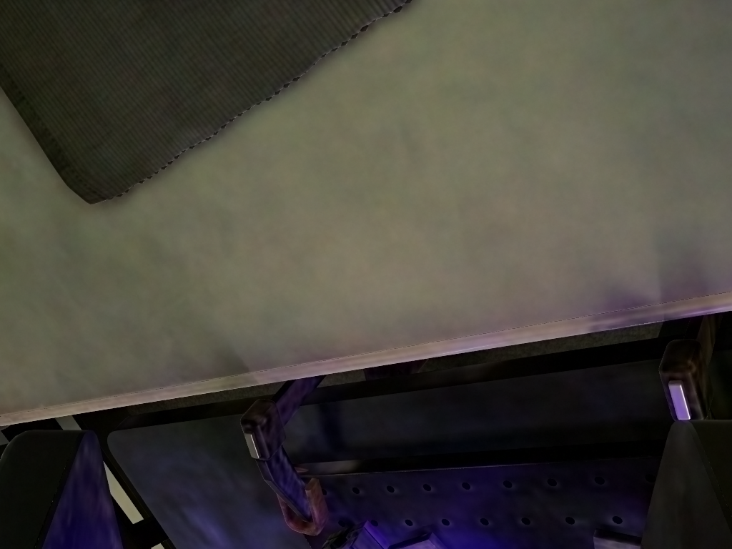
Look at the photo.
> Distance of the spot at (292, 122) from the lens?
around 15.2 in
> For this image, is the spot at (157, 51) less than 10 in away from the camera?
nope
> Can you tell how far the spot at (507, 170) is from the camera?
around 13.8 in
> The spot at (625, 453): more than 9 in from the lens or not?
yep
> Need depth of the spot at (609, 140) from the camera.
around 12.8 in
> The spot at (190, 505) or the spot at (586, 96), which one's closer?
the spot at (586, 96)
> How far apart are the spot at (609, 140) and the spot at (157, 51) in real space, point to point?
around 8.0 in
